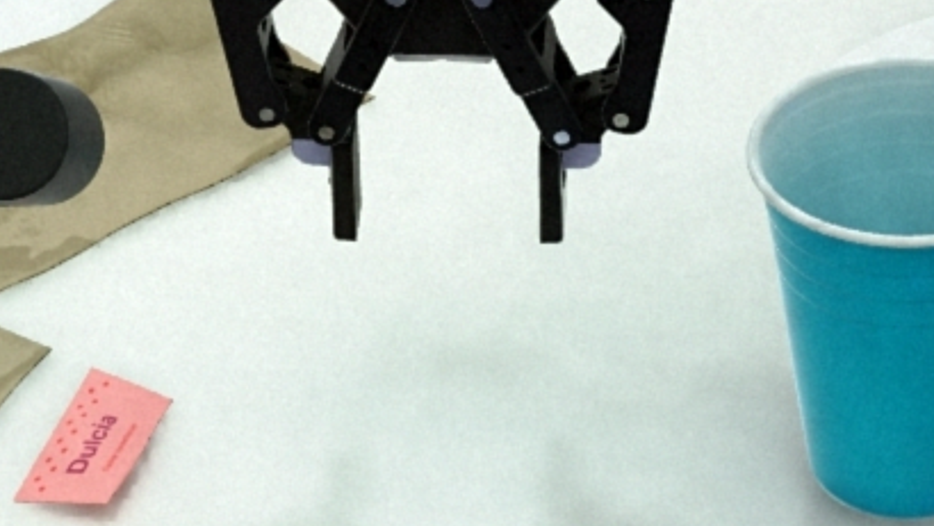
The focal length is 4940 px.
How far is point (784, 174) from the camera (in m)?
1.488
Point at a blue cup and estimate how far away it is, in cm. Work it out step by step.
Position in the image: (891, 397)
Opposite edges: (832, 495), (931, 57)
Apparent span = √((931 - 832)² + (495 - 57)²) = 449 px
Real span ≈ 13.7 cm
Distance from the camera = focal length × real span / apparent span = 4940 × 13.7 / 449 = 150.7 cm
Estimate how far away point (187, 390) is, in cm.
158.1
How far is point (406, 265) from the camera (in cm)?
162.6
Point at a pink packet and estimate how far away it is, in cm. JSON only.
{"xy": [101, 422], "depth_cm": 156.1}
